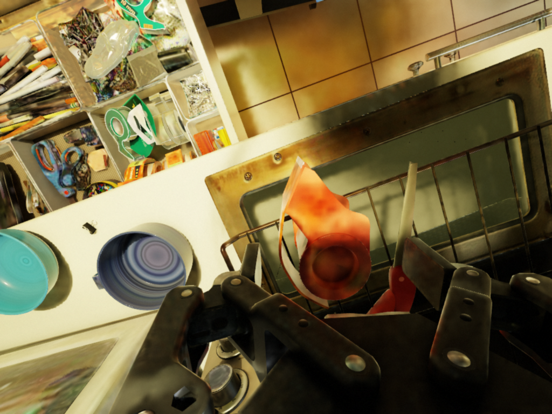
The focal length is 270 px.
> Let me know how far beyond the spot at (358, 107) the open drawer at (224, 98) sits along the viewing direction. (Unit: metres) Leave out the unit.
0.076
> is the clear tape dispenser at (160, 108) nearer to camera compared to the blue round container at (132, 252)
No.
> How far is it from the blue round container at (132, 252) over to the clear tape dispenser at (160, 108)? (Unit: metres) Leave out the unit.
0.281
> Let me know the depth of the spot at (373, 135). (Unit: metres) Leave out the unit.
0.275
